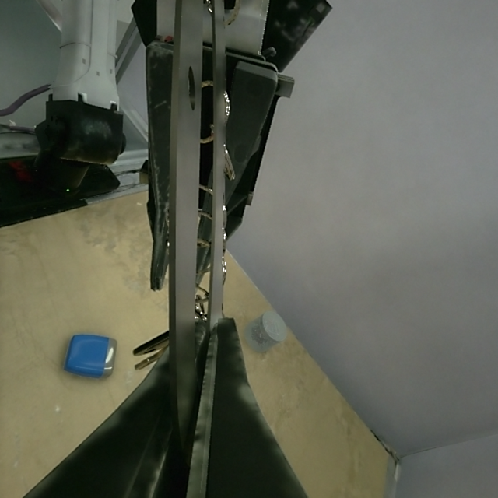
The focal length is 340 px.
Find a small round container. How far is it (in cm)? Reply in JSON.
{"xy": [260, 340], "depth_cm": 57.8}
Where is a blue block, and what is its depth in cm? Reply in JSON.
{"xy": [82, 350], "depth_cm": 39.2}
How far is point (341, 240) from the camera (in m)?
0.641
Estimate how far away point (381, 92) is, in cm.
54.0
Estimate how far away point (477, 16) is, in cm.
46.3
